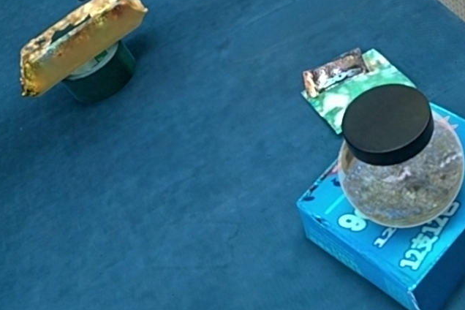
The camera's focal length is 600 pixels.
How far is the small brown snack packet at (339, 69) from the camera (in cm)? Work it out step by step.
Physical span ≈ 7.3 cm
Edge pixels: (305, 85), (363, 59)
Span in the image = √((363 − 305)² + (85 − 59)²) = 64 px
Depth = focal length × physical span / span in the image = 600 × 7.3 / 64 = 68.4 cm
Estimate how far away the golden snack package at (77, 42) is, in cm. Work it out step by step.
Physical span ≈ 6.2 cm
Edge pixels: (62, 20), (89, 59)
Span in the image = √((89 − 62)² + (59 − 20)²) = 47 px
Depth = focal length × physical span / span in the image = 600 × 6.2 / 47 = 79.1 cm
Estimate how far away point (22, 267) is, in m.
0.685
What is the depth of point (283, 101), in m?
0.704
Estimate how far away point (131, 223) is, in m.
0.670
